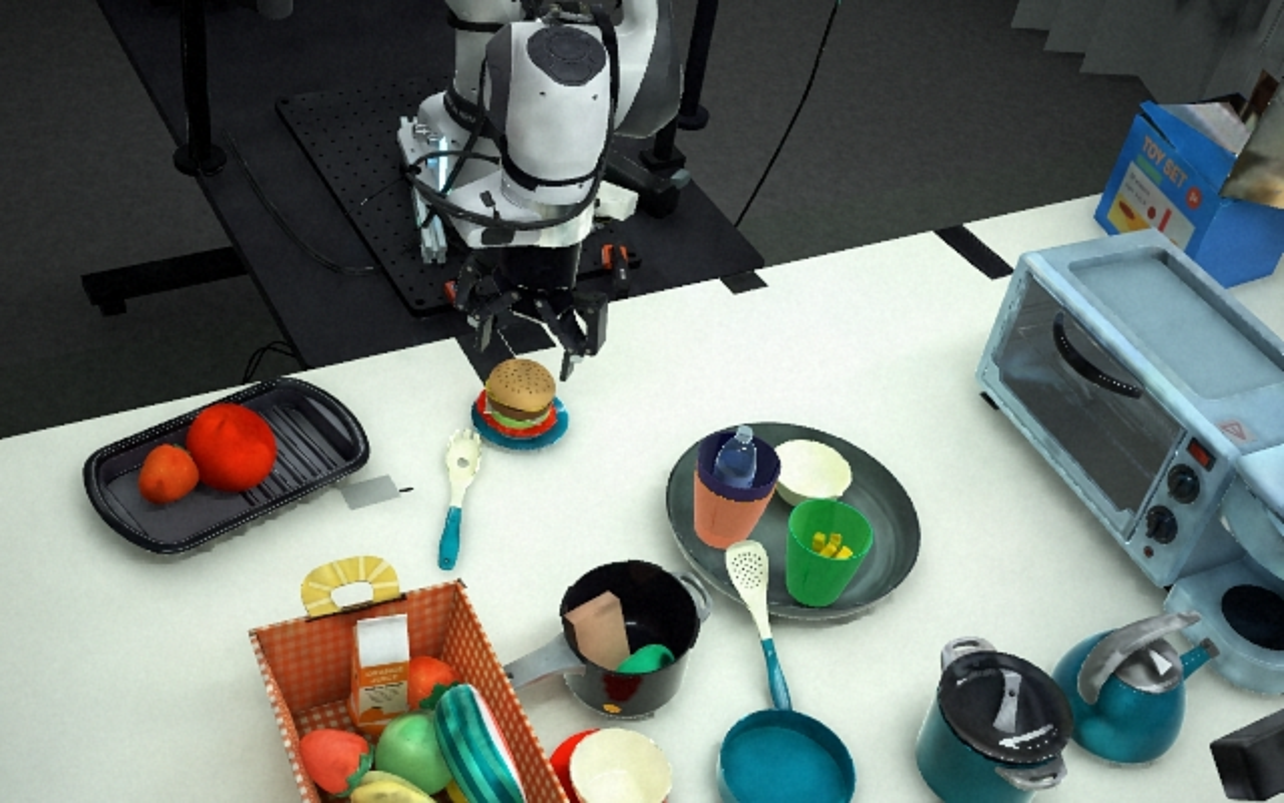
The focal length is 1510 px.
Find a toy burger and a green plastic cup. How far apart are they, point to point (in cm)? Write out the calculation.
Toy burger: at (524, 400), depth ≈ 147.8 cm
Green plastic cup: at (809, 579), depth ≈ 136.4 cm
Gap across the image ≈ 31.2 cm
Depth gap = 147.8 - 136.4 = 11.4 cm
Straight-line distance = √(gap across the image² + depth gap²) = √(31.2² + 11.4²) = 33.2 cm
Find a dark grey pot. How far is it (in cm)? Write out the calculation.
Pixel: (645, 595)
Opposite edges: (589, 707), (626, 560)
Size in pixels = √((626 - 589)² + (707 - 560)²) = 152 px
Physical size ≈ 12.7 cm
Distance from the camera = focal length · physical size / size in pixels = 1510 · 12.7 / 152 = 126.2 cm
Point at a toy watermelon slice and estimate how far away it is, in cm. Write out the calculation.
Pixel: (494, 767)
Opposite edges: (445, 763), (504, 738)
Size in pixels = √((504 - 445)² + (763 - 738)²) = 64 px
Physical size ≈ 4.8 cm
Distance from the camera = focal length · physical size / size in pixels = 1510 · 4.8 / 64 = 113.2 cm
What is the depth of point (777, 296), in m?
1.766
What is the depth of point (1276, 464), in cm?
133.4
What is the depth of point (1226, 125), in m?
1.880
